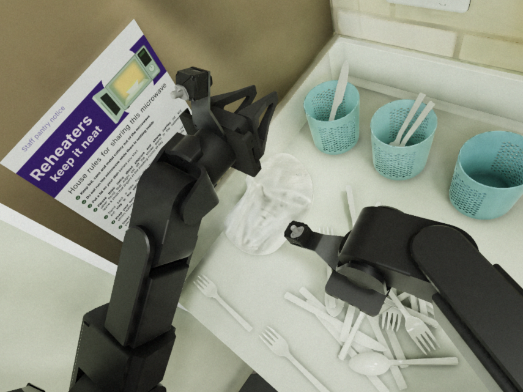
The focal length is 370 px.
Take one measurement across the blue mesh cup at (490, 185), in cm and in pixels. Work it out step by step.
Real span ≈ 13.1 cm
Opposite edges: (482, 219), (504, 130)
Apparent span = √((504 − 482)² + (219 − 130)²) = 92 px
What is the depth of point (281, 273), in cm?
63.0
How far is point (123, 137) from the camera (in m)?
0.457
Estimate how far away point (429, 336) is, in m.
0.513
